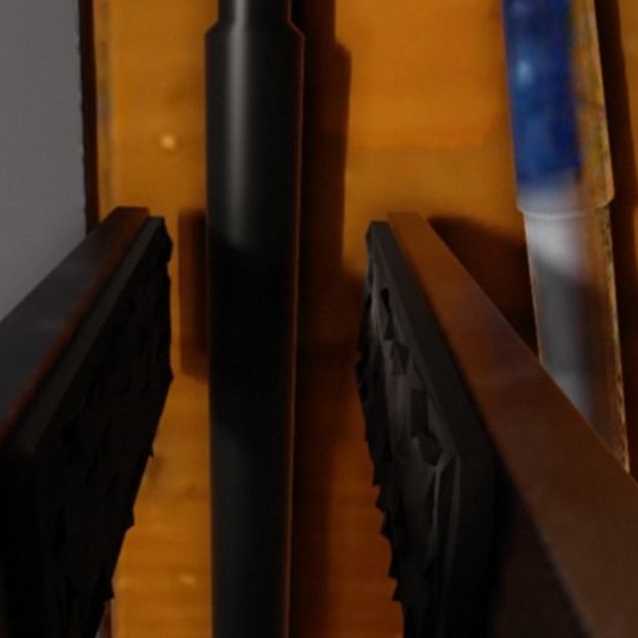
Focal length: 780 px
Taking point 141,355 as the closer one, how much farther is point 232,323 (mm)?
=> 20mm, approximately.
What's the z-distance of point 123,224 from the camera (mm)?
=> About 84mm from the camera.
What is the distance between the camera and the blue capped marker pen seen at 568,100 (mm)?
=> Roughly 87mm from the viewpoint.
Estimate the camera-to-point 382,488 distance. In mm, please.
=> Point 382,488 sits about 75mm away.
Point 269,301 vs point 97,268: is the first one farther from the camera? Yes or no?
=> Yes
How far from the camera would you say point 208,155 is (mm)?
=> Close to 89mm.
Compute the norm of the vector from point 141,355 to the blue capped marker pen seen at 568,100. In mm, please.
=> The distance is about 54mm.
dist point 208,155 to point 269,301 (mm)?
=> I get 19mm.
